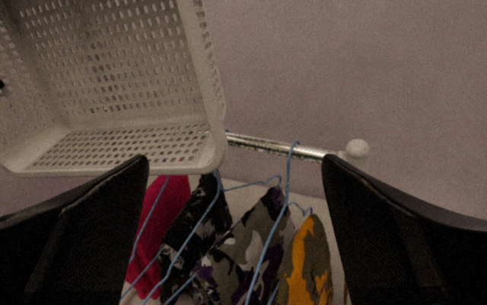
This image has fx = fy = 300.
How far should the end effector advance along its axis to be level with the point at column 95, row 122?
Answer:
0.220 m
gripper to the blue hanger at column 173, row 261: go left or go right?
Answer:
left
Which way must you shift to be aligned with the white plastic basket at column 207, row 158: left or right?
Answer:
left
What forward distance along the approach axis separates the fingertips from the white plastic basket?
Answer:
0.096 m
Euclidean distance, fingertips → the point at column 151, row 108?
Answer:
0.319 m
Is the target, the point at column 7, row 138, left or right of where the fingers are?
Answer:
left
Along the approach direction, how far is the point at column 7, row 138 past the fingertips?
Answer:
0.172 m
Relative to my gripper, is the point at column 95, row 122 on the left or the right?
Answer:
left
